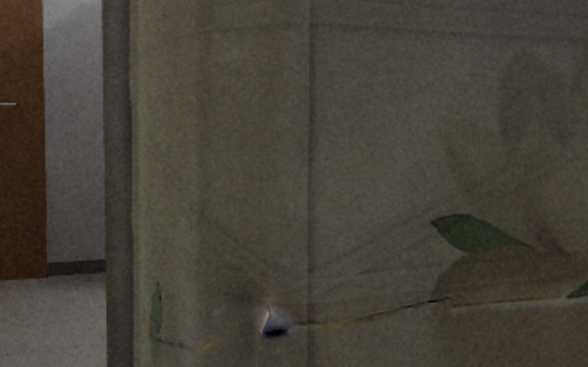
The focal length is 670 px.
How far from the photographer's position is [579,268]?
0.799 m

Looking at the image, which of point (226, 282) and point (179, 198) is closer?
point (226, 282)

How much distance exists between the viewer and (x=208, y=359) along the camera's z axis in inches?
31.06

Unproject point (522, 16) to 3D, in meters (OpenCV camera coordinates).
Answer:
(0.265, -0.193, 0.750)

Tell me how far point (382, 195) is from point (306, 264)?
0.110 meters

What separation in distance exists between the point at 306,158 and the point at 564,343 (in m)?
0.404

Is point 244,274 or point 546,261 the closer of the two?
point 244,274

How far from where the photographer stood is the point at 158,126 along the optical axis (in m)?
0.919

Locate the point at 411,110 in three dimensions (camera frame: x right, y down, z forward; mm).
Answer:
(128, -80, 723)

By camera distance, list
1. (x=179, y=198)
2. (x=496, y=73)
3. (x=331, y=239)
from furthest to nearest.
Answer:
(x=179, y=198)
(x=496, y=73)
(x=331, y=239)

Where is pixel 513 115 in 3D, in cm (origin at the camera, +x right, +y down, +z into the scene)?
(25.5, -7.9, 75.9)

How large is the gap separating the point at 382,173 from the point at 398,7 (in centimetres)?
18.0

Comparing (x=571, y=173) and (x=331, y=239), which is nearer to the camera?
(x=331, y=239)

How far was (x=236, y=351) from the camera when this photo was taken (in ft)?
2.476

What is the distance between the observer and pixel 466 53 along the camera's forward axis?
73.9cm

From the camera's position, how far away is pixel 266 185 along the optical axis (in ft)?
2.326

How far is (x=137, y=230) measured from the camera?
1.130 meters

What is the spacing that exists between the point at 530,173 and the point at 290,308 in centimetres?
32.2

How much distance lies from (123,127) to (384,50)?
285 mm

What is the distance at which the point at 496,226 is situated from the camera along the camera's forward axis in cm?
76.4

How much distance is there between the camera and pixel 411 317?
740 millimetres

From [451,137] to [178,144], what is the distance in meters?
0.338

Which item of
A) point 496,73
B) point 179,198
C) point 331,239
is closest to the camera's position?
point 331,239
